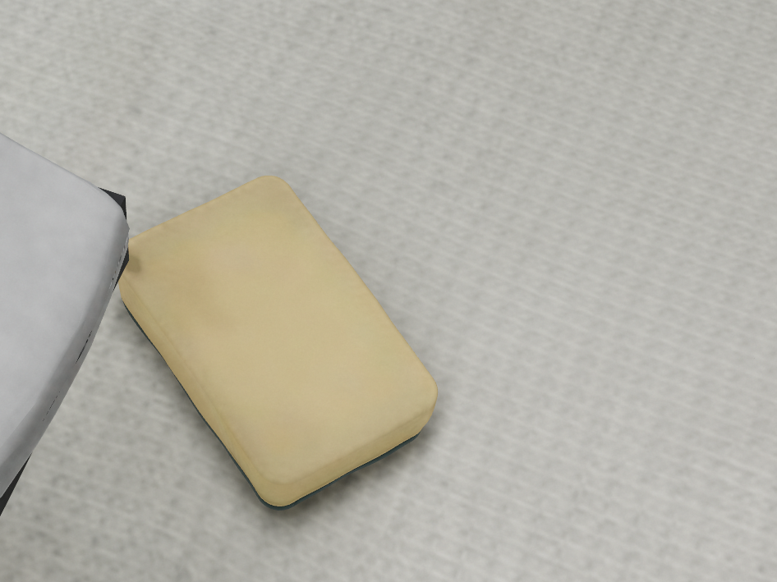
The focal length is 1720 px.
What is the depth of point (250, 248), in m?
0.633
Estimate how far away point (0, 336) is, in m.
0.312
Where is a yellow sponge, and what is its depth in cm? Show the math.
Location: (314, 407)
Edges: (186, 211), (366, 467)
Apparent span = √((366 - 186)² + (467 - 211)²) = 313 px
True span ≈ 11.7 cm
Distance from the camera = focal length · true span / apparent span = 1720 · 11.7 / 313 = 64.3 cm
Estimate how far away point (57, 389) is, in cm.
31.8
